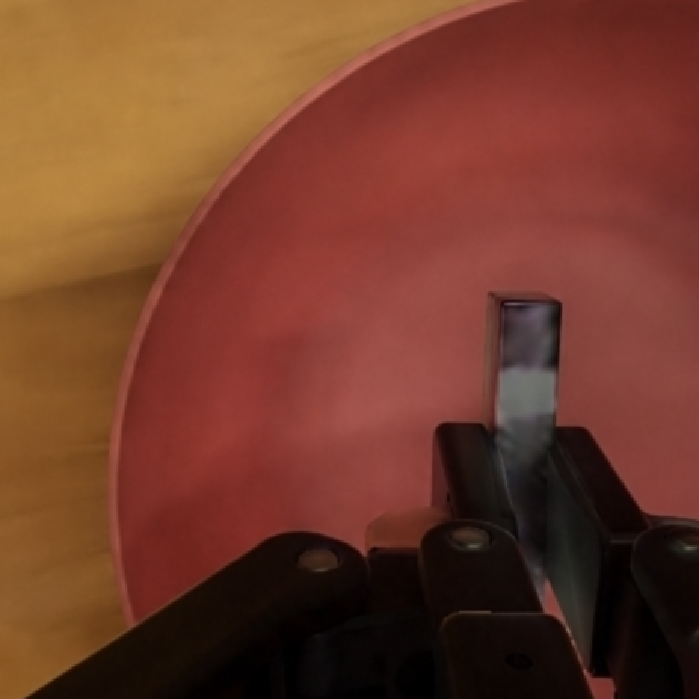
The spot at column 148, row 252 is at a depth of 23 cm.
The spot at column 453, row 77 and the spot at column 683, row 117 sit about 5 cm from each other.
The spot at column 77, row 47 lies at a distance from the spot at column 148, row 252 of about 5 cm.
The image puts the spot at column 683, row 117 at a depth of 21 cm.
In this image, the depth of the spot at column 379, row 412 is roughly 24 cm.
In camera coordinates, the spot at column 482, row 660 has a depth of 9 cm.
